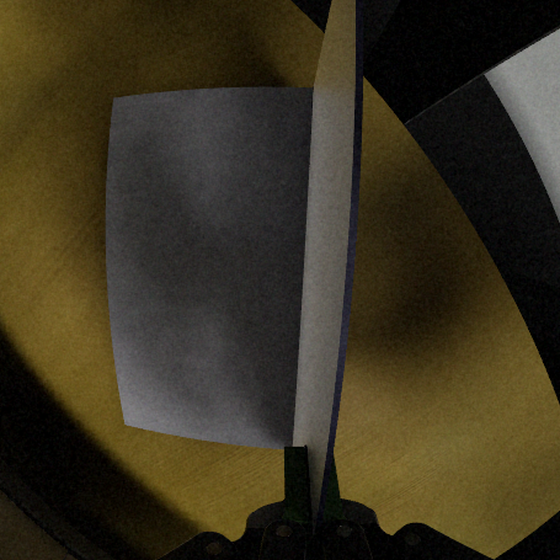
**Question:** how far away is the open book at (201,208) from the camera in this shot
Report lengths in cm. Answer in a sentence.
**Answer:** From the viewpoint of this photo, the open book at (201,208) is 22.1 cm away.

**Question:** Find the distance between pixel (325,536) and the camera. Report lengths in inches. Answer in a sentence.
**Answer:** Pixel (325,536) has a depth from the camera of 3.0 in.

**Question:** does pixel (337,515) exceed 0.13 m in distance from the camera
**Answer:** Nope

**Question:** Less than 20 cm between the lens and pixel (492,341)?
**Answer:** Nope

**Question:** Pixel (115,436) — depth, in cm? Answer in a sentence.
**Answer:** In camera coordinates, pixel (115,436) has a depth of 30.6 cm.

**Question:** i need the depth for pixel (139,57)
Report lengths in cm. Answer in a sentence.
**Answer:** The distance from the camera to pixel (139,57) is 23.2 cm.

